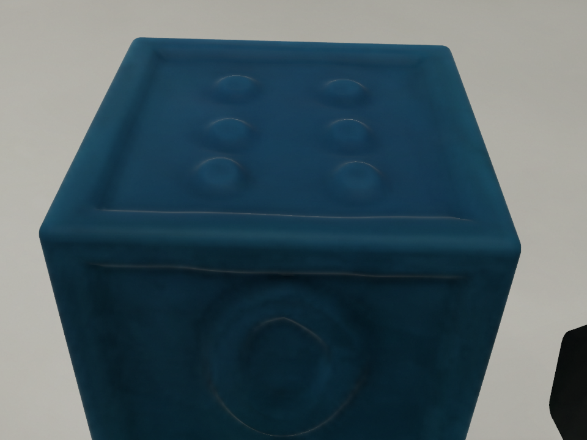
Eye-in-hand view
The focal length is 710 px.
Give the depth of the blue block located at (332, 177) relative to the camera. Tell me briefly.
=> Somewhere near 0.089 m.
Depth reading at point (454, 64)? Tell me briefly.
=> About 0.113 m from the camera.
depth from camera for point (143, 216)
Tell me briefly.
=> About 0.080 m from the camera.
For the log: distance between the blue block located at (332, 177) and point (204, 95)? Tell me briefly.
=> It comes to 0.029 m.
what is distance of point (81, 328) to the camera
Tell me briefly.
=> Around 0.087 m.
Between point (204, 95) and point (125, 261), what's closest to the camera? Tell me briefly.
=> Point (125, 261) is nearer the lens.
